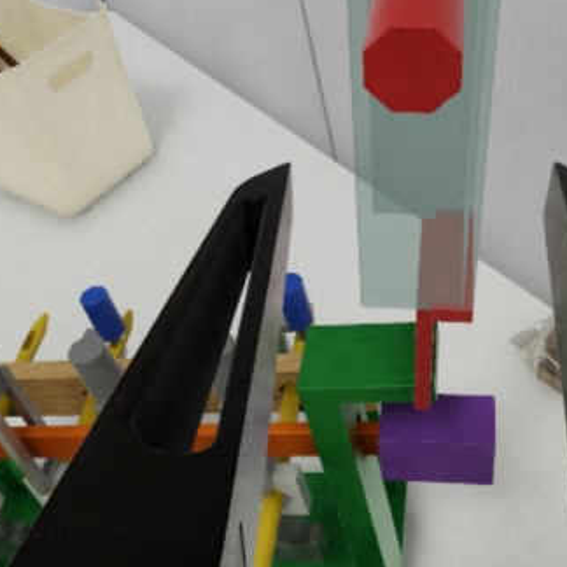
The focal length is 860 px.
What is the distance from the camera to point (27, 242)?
2.043 ft

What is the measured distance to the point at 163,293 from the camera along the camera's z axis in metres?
0.55

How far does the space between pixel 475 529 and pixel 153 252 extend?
0.29 m

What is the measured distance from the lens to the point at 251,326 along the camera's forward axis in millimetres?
92

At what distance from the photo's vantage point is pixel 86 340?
287 millimetres

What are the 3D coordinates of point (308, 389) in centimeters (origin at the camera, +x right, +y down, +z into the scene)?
(0.8, 3.2, 26.0)

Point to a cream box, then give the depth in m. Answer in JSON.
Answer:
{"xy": [93, 133], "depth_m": 0.614}

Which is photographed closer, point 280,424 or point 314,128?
point 280,424

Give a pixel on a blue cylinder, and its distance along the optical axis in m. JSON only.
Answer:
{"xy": [97, 310], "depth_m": 0.379}

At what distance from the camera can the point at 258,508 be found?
9.7cm

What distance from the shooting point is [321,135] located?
2.067ft

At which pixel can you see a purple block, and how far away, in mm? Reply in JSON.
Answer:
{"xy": [461, 450], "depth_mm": 276}

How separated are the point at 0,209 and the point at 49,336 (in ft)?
0.52

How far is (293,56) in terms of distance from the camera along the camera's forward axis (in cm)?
60.0

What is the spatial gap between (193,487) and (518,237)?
1.396ft

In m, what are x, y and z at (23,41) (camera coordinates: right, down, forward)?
(-0.199, -0.187, 0.676)

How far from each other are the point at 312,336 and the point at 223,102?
0.46m

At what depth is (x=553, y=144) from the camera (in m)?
0.40
